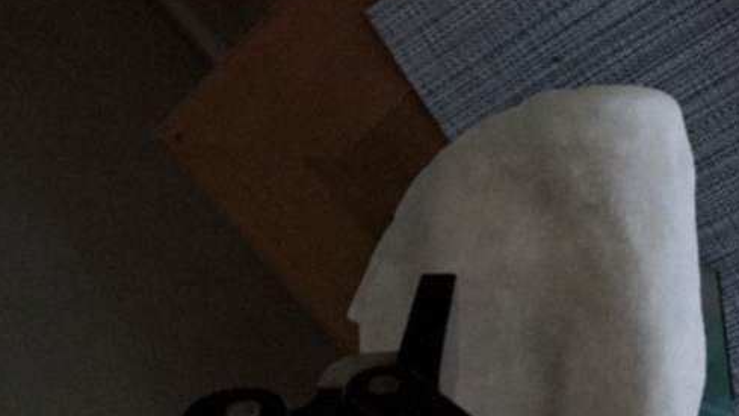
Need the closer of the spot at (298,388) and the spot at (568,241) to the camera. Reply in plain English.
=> The spot at (568,241), I think.
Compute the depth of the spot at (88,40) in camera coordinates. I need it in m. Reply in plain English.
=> 0.964 m, roughly.
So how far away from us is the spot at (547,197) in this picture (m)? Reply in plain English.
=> Somewhere near 0.254 m.
